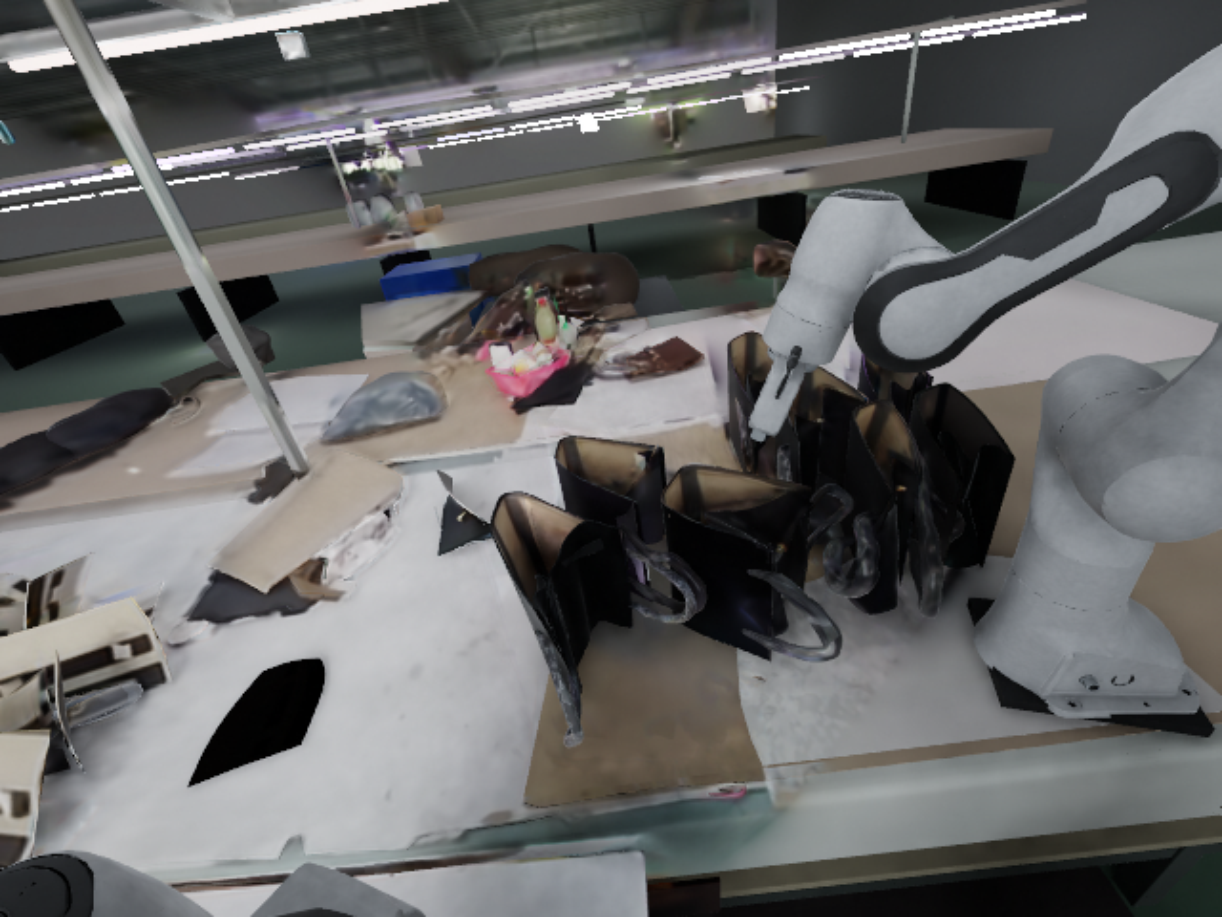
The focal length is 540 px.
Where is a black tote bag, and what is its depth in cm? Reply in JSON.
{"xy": [548, 547], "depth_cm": 86.2}
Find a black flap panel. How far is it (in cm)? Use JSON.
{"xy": [260, 711], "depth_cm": 82.2}
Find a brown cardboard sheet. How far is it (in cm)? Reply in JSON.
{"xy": [659, 717], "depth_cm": 73.2}
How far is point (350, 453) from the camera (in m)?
1.54
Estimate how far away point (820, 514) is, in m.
1.04
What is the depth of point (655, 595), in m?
0.84
